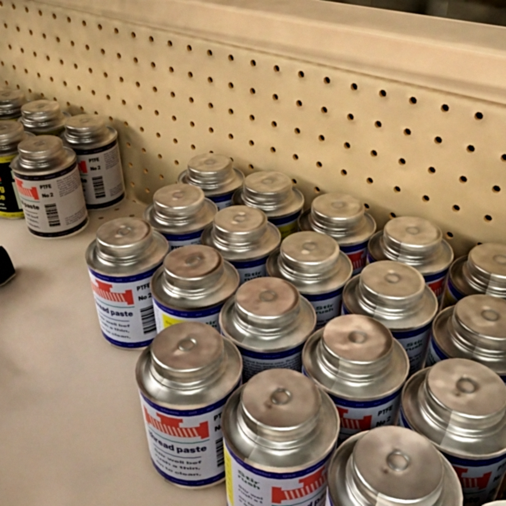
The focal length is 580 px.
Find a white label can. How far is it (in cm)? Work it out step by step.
Position in the image: (42, 196)
Endpoints: (38, 135), (59, 239)
Size in the image = √((59 − 38)² + (239 − 135)²) = 106 px
Actual size ≈ 11.1 cm
Depth = focal length × actual size / size in the image = 580 × 11.1 / 106 = 60.7 cm
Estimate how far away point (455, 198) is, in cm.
46.2
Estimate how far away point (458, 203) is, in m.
0.46
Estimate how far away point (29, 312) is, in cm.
53.2
